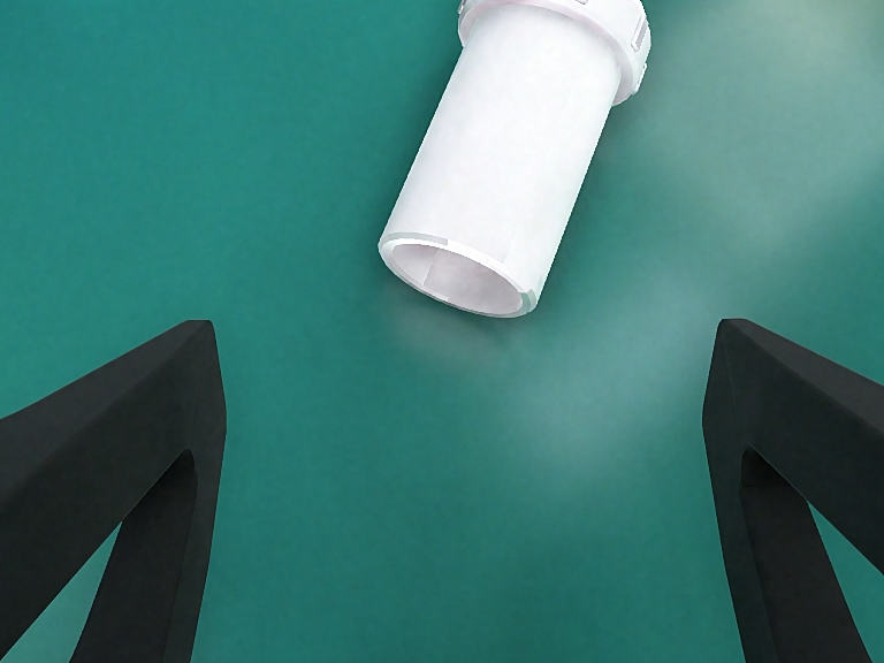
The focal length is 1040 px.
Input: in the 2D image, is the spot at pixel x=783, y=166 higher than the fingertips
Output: yes
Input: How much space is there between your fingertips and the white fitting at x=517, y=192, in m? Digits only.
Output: 0.038
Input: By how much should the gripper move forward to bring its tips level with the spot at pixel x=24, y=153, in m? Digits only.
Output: 0.064
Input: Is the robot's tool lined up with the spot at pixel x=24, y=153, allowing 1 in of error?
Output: no
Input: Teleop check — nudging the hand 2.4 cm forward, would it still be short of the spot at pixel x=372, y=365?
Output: yes
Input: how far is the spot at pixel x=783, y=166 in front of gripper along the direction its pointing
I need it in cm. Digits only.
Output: 6.9
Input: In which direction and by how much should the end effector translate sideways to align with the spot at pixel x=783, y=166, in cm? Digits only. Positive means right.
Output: 5.5
